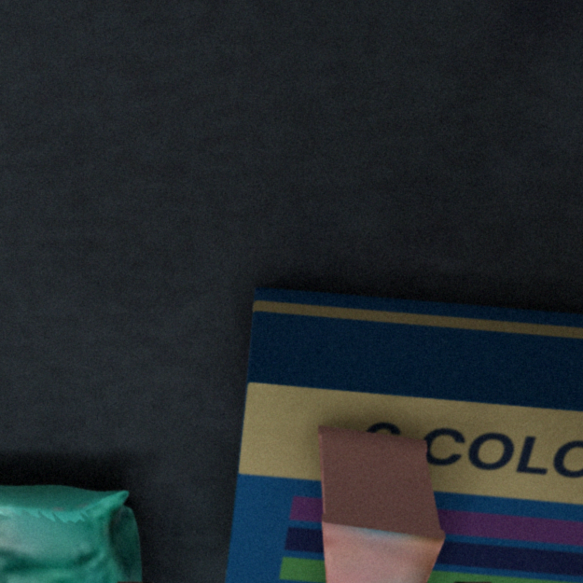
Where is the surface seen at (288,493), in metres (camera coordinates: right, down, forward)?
(-0.001, 0.050, 0.257)

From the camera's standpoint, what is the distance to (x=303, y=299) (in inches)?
11.09

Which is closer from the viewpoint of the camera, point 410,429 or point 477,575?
point 410,429

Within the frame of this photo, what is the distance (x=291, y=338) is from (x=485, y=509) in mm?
64

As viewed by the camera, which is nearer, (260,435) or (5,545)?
(260,435)

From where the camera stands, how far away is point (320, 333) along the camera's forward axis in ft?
0.874

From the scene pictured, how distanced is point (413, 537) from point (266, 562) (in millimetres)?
61

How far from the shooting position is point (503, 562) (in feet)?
0.875

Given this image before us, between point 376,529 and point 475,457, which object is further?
point 475,457

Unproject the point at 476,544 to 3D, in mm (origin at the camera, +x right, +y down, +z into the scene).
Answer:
(47, 64, 264)

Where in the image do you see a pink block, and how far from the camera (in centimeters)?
(393, 540), 22.0 centimeters

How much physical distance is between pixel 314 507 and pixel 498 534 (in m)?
0.047

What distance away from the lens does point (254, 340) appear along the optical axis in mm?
260

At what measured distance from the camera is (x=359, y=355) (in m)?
0.258

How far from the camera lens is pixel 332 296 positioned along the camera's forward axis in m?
0.285

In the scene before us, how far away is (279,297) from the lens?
0.925ft

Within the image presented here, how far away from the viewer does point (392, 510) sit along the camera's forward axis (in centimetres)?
22.4

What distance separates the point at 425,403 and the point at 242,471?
0.157 feet
